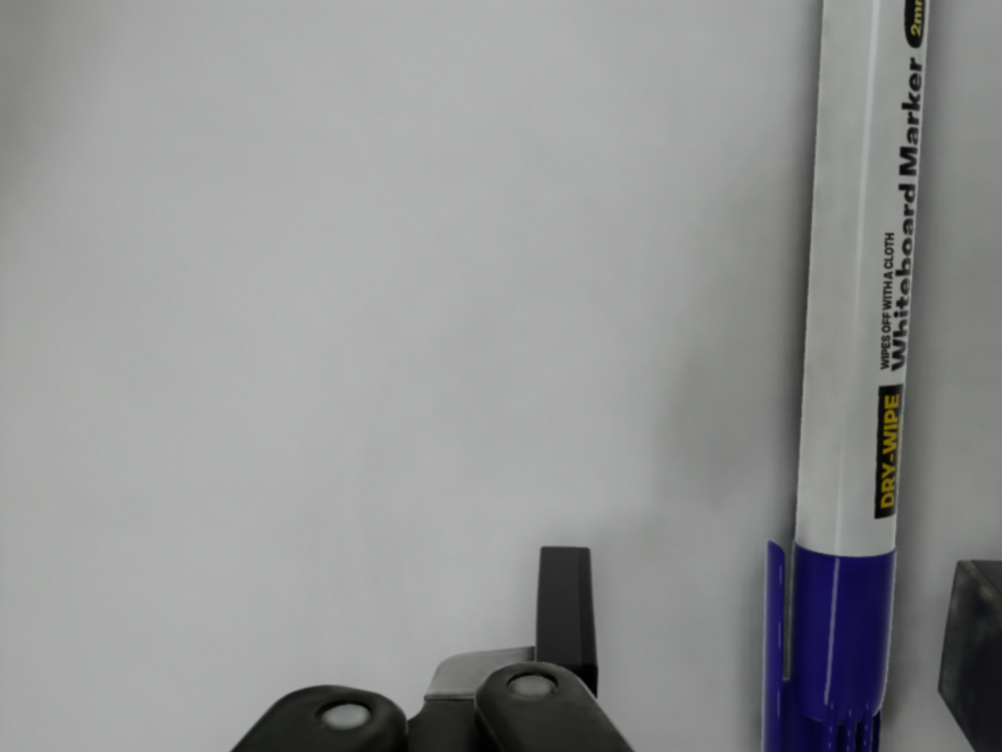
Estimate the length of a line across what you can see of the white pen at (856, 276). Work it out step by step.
Physical size ~ 1.5 cm
Edges: (809, 274), (912, 279)
Size in the image = sqrt((912 - 809)**2 + (279 - 274)**2) = 103 px
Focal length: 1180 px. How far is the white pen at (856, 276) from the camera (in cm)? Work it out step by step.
Distance = focal length * physical size / size in the image = 1180 * 1.5 / 103 = 17.2 cm
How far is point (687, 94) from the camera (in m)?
0.179
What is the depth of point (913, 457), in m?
0.189
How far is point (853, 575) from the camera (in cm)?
17.6
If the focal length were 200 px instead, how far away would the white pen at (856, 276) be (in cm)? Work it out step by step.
Distance = focal length * physical size / size in the image = 200 * 1.5 / 103 = 2.9 cm
